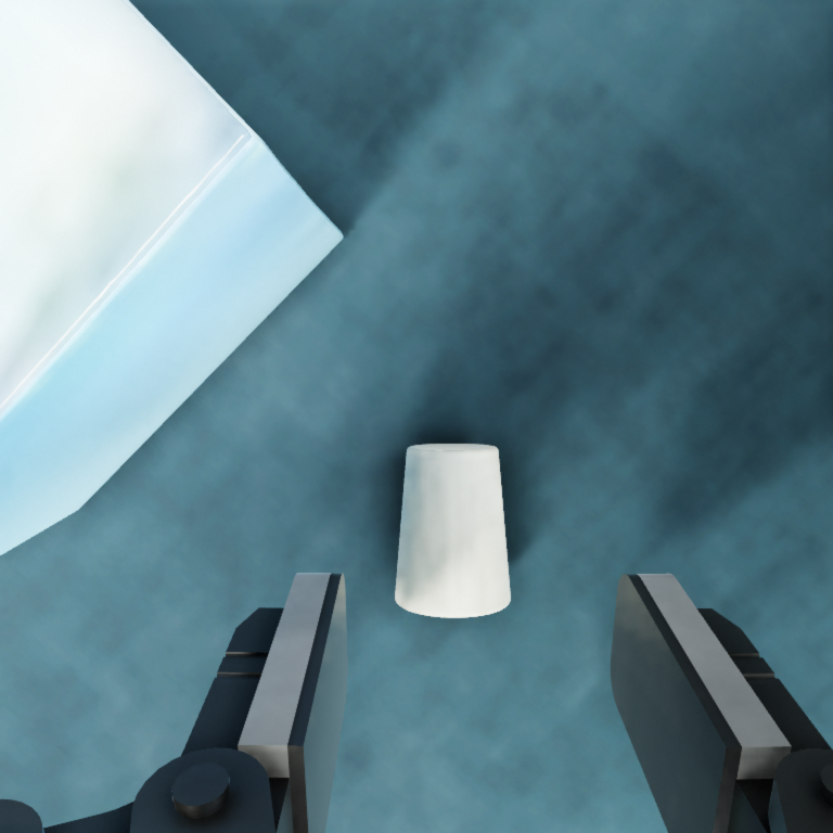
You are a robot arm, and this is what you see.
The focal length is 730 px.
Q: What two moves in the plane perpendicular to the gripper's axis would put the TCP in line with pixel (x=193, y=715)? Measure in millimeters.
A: left by 53, down by 35
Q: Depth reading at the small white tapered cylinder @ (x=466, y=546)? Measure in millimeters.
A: 120
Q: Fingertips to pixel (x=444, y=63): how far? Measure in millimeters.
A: 97
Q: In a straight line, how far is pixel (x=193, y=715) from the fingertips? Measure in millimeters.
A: 69
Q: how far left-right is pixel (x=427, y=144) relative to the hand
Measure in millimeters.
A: left by 8
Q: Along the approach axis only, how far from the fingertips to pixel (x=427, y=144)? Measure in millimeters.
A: 46
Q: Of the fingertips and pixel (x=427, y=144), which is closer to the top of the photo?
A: pixel (x=427, y=144)
